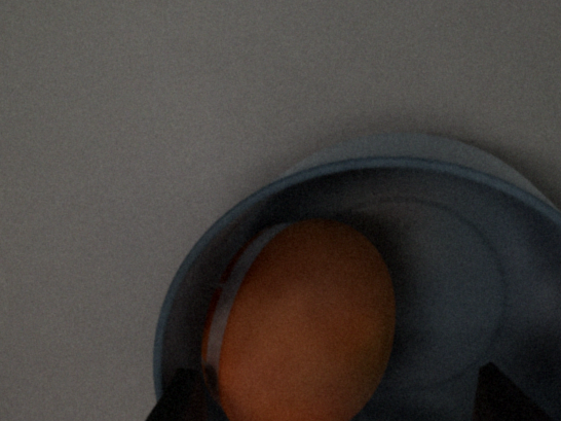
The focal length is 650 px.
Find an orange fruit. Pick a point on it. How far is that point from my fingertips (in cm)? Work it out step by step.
Where the fingertips would meet: at (337, 371), depth ≈ 16.3 cm
Orange fruit: at (266, 337), depth ≈ 14.4 cm
Forward = object depth − fingertip depth = 14.4 − 16.3 = -1.9 cm
Right of the fingertips ≈ -1.6 cm
Down from the fingertips ≈ -1.2 cm
Distance = √(forward² + right² + down²) = √((-1.9)² + (-1.6)² + (-1.2)²) = 2.8 cm
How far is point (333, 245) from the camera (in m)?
0.157
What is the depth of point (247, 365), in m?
0.145
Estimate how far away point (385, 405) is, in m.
0.207
